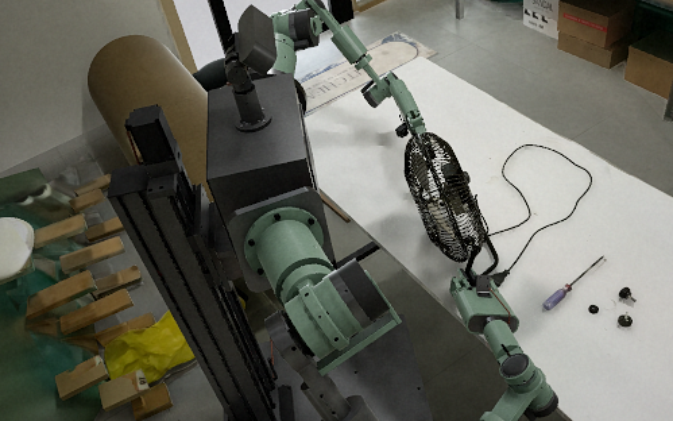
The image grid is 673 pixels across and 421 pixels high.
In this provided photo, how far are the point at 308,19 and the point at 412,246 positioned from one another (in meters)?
0.59

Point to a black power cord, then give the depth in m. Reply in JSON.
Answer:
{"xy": [499, 275], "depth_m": 1.446}

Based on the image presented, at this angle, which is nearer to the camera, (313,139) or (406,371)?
(406,371)

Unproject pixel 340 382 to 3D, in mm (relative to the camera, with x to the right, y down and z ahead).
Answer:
(11, 496, 1834)

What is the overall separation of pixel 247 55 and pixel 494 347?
64.1 centimetres

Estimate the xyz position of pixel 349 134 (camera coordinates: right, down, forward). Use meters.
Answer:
(0.040, -0.231, 1.940)

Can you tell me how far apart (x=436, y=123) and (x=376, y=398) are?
81.6 cm

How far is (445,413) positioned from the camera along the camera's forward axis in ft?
6.93

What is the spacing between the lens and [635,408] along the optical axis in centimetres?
118.9

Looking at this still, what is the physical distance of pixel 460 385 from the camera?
2.18m

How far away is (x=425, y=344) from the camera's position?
7.601 feet

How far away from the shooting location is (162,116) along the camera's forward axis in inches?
43.13

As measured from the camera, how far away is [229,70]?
3.316 feet

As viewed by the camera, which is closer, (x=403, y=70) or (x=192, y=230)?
(x=192, y=230)

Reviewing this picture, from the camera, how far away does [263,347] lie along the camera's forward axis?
196.5cm

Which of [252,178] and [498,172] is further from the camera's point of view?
[498,172]

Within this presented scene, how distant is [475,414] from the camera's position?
6.865 ft

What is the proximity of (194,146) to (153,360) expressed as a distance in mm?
850
